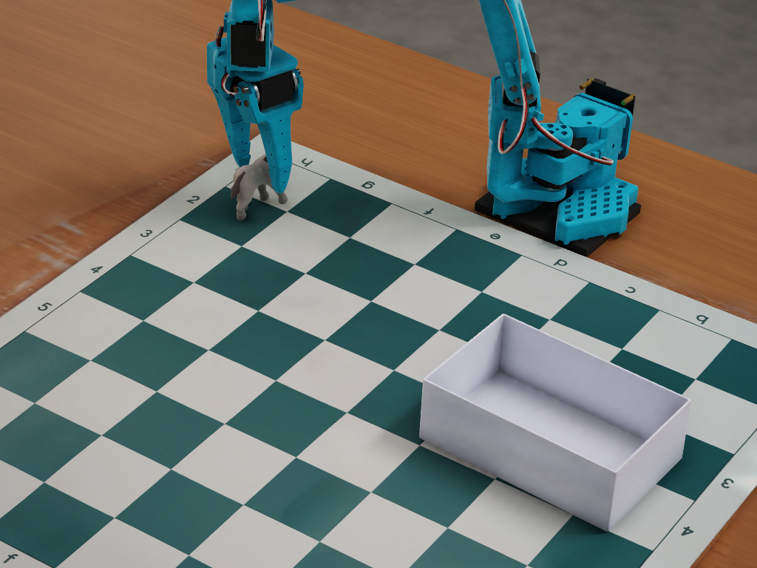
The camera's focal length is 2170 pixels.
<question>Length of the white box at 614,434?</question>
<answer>approximately 0.16 metres</answer>
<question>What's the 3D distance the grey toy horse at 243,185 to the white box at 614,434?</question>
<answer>approximately 0.35 metres</answer>
